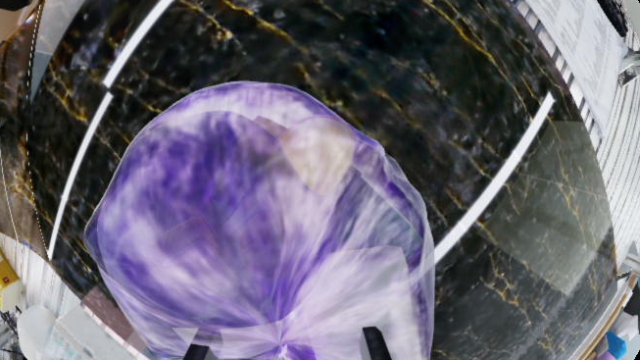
Input: Report the distance the white tip box at [77, 327] lies ahead of the fingertips along the gripper's heading. (Unit: centimeters)
Output: 7.2 centimeters
Input: What is the spot at pixel [295, 10]'s position relative to the fingertips, in the tool frame (centimeters)?
Output: right 0.1 centimeters, up 19.8 centimeters and forward 9.9 centimeters
Input: How far do I shift left or right to line up with the white tip box at [77, 327] (centimeters)?
Output: left 28.2 centimeters
Input: Give the two-axis move, ignoring depth, that centers the gripper on the spot at pixel [480, 317]. (Unit: centimeters)
Output: right 21.9 centimeters and down 10.5 centimeters
Input: how far do the fingers have to go forward to get to the spot at pixel [480, 317]
(Unit: centimeters)
Output: 9.9 centimeters
